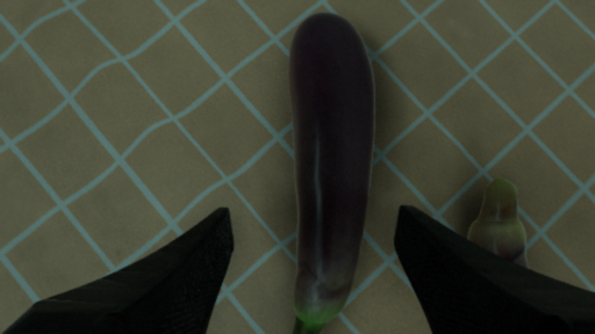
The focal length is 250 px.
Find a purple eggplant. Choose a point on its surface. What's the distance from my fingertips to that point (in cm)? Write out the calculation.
Where the fingertips would meet: pixel (314, 223), depth ≈ 11.8 cm
Purple eggplant: pixel (346, 136), depth ≈ 10.9 cm
Ahead = object depth - fingertip depth = 10.9 - 11.8 = -0.9 cm
Right of the fingertips ≈ 1.3 cm
Down from the fingertips ≈ -4.0 cm
Total distance = sqrt(ahead^2 + right^2 + down^2) = sqrt((-0.9)^2 + 1.3^2 + (-4.0)^2) = 4.3 cm
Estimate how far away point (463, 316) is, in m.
0.07
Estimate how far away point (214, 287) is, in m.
0.10
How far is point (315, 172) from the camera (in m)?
0.11
